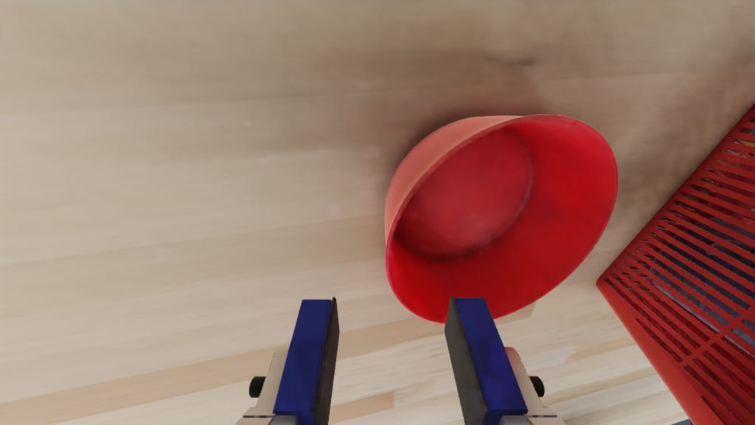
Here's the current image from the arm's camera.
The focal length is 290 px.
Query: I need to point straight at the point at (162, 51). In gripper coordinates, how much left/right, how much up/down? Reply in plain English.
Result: The alignment correction needed for the point at (162, 51) in gripper coordinates is 0.088 m to the left and 0.081 m up.
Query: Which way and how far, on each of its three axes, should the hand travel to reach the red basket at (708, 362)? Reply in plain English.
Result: The end effector reaches the red basket with its fingertips after moving 0.196 m to the right, 0.084 m down and 0.034 m forward.
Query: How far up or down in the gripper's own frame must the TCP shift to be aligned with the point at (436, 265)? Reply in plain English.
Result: The gripper's vertical error to the point at (436, 265), expressed in its own frame, is 0.044 m down.
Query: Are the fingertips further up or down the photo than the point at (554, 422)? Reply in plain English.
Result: In the photo, the fingertips appear further up.
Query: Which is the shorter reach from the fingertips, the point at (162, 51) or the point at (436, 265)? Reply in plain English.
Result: The jaws are nearer to one of the point at (162, 51) and the point at (436, 265), namely the point at (436, 265).
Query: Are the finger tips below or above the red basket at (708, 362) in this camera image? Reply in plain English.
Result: The finger tips appear above the red basket at (708, 362) in the camera image.
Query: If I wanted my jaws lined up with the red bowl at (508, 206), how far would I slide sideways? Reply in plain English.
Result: The side-to-side move that centers the gripper on the red bowl is 0.079 m to the right.
